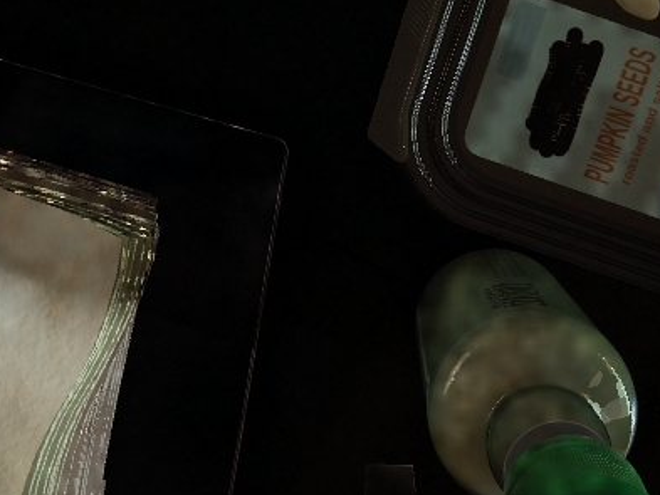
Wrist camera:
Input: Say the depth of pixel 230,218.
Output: 11.5 inches, roughly.
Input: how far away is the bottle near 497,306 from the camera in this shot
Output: The depth is 9.7 inches.
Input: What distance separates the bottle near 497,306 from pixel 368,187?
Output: roughly 3.7 inches
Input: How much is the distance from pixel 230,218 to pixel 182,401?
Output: Estimated: 2.2 inches.
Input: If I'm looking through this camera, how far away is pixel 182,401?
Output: Depth: 11.9 inches.
